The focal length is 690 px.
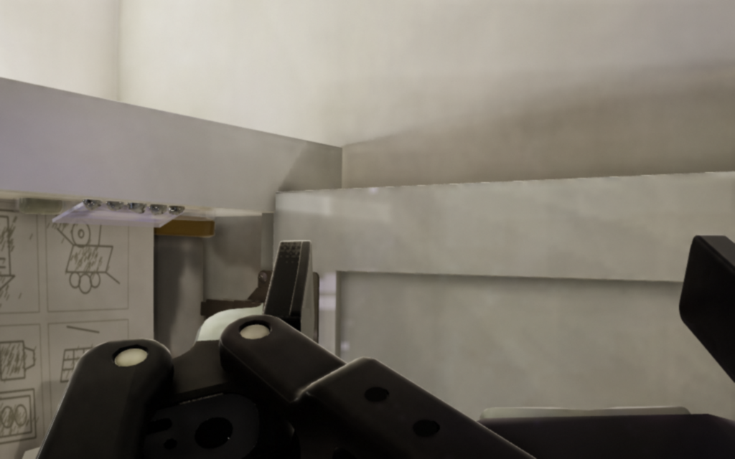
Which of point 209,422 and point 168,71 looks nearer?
point 209,422

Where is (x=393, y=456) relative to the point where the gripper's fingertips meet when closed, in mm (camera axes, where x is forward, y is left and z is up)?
(-90, 27, -21)

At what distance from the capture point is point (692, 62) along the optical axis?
40.7 cm

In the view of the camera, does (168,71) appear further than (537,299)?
Yes

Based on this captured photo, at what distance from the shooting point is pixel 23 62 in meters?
0.663

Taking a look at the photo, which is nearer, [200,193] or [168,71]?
[200,193]

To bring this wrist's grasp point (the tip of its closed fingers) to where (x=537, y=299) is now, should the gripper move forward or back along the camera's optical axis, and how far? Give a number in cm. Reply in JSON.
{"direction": "forward", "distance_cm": 22.9}

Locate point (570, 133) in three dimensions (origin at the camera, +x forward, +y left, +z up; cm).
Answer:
(44.9, -13.3, 6.3)

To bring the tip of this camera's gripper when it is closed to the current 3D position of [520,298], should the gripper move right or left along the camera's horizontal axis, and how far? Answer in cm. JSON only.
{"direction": "right", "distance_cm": 6.0}

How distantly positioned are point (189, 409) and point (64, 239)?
37.4 cm

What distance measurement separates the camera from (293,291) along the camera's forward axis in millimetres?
130

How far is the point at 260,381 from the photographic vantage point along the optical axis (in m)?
0.101

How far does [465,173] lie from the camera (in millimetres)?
494

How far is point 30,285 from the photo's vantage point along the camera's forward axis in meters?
0.423

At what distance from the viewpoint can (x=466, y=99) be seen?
495mm

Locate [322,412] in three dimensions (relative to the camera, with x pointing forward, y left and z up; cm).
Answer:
(9.0, 0.6, -2.4)

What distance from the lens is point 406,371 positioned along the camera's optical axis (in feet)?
1.457

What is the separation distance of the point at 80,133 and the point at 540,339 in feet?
0.928

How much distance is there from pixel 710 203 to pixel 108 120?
32.6cm

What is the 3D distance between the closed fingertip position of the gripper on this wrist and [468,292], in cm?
25.7

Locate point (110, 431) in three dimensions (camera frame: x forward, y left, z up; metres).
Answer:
(0.089, 0.033, -0.026)

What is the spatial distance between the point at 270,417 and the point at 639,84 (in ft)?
1.252

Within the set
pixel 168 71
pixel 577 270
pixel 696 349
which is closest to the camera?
pixel 696 349

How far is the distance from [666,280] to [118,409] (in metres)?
0.326

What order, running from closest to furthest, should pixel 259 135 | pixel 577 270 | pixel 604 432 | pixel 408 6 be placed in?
pixel 604 432, pixel 577 270, pixel 259 135, pixel 408 6

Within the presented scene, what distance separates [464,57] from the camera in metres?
0.497

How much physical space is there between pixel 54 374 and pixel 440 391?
0.245 m
